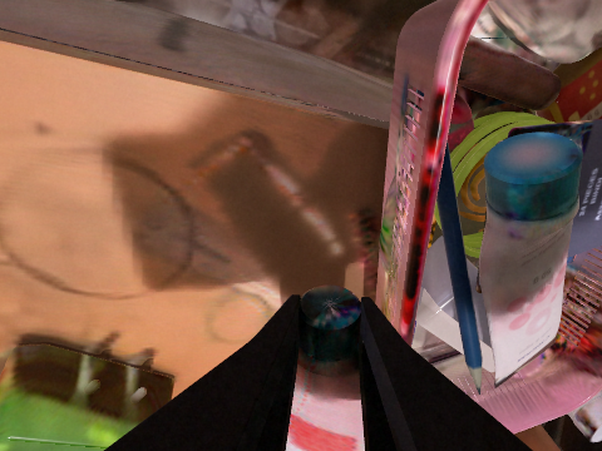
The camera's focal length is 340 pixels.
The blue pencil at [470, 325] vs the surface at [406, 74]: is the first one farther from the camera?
yes
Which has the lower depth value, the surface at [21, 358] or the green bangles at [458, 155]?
the green bangles at [458, 155]
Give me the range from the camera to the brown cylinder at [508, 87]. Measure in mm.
approx. 127 mm
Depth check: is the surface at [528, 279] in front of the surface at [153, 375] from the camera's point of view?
yes
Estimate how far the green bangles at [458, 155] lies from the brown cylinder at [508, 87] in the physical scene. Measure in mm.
approx. 31 mm
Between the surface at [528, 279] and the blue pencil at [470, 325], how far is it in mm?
approx. 32 mm
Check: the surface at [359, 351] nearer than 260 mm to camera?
yes
